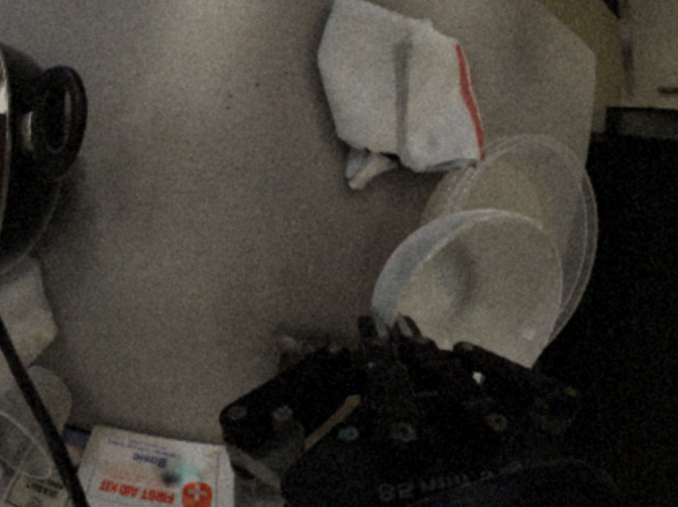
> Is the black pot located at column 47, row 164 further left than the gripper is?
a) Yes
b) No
a
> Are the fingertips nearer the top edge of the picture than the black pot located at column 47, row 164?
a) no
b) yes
a
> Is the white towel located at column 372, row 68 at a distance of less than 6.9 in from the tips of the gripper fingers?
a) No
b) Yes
a
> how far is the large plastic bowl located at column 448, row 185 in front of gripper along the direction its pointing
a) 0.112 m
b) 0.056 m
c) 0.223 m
a
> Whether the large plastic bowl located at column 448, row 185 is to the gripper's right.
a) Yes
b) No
a
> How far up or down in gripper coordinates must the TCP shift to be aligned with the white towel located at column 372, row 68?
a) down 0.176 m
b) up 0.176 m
b
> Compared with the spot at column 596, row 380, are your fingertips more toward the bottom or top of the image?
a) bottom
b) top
b
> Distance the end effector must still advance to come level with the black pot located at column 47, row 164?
0.010 m
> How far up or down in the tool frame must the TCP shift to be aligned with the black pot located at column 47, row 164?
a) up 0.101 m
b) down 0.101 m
a
